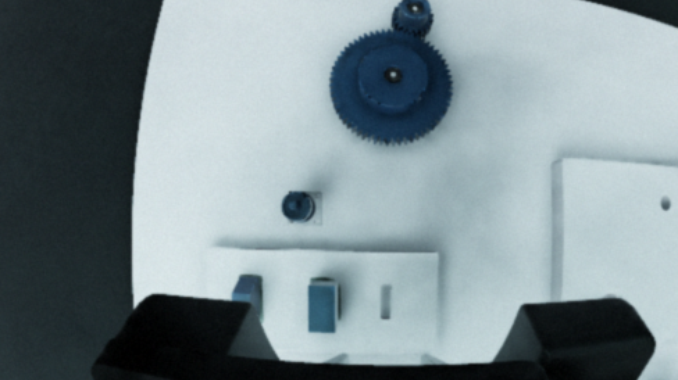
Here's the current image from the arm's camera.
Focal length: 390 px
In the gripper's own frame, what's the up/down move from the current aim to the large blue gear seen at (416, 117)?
up: 0.083m

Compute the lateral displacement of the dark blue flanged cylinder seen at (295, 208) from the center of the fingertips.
left: 0.037m

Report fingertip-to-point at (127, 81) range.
0.218m

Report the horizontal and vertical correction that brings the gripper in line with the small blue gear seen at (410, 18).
right: 0.013m, up: 0.131m

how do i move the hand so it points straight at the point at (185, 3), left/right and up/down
left: 0.122m, up: 0.152m

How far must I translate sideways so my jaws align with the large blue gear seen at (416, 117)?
right: 0.015m

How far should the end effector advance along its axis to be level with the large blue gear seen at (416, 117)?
0.078m

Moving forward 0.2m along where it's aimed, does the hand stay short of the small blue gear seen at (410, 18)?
no

